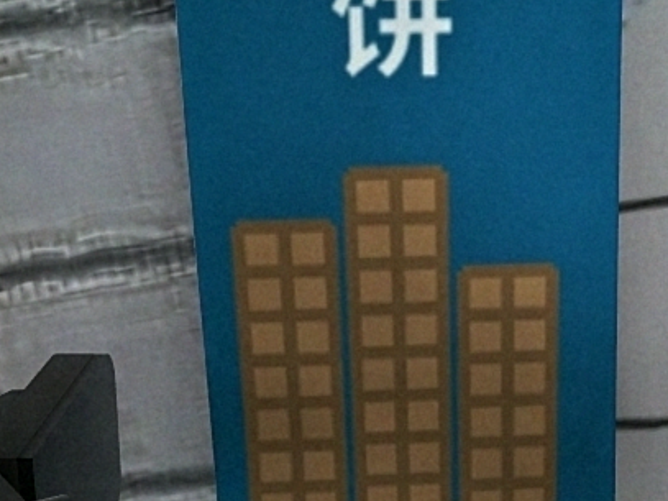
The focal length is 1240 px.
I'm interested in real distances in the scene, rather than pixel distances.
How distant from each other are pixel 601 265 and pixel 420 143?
1.04 inches

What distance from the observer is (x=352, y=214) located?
14.5 cm

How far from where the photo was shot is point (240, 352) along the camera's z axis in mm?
149

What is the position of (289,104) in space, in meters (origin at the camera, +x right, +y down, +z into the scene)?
(-0.005, -0.017, 0.142)

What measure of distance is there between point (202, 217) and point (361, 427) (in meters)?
0.032

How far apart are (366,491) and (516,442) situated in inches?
0.77

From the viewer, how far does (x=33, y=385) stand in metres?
0.147

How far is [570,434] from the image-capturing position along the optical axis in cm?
15.2

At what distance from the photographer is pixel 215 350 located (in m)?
0.148

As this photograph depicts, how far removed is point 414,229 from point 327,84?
0.020 m

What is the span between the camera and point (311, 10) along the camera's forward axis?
0.139 meters

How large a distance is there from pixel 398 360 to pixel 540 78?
0.123ft

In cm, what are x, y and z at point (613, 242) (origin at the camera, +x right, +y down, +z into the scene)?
(3.3, -0.1, 14.7)

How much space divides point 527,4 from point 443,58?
1.1cm

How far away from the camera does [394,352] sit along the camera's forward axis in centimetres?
14.9

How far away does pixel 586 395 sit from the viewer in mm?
151

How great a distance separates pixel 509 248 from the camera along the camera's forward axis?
0.482ft

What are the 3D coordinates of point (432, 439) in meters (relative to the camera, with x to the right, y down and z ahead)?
(0.012, 0.023, 0.152)
